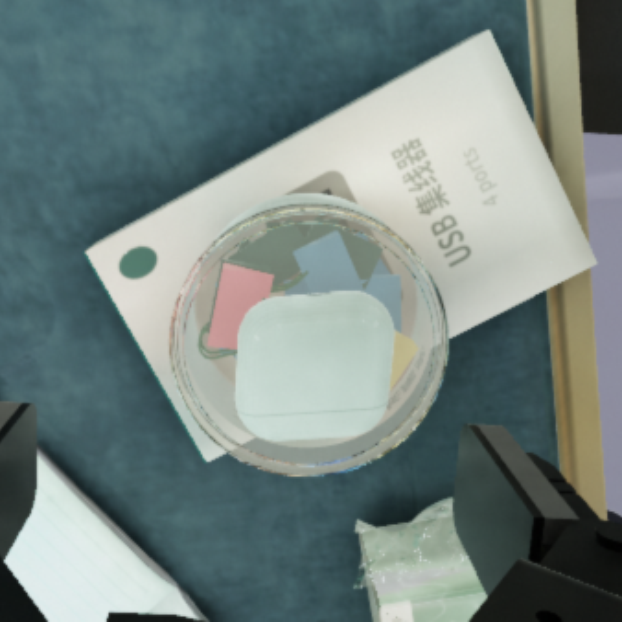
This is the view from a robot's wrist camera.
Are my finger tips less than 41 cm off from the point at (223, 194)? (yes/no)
yes

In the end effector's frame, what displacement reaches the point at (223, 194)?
1.1 cm left; 3.3 cm up; 18.1 cm forward

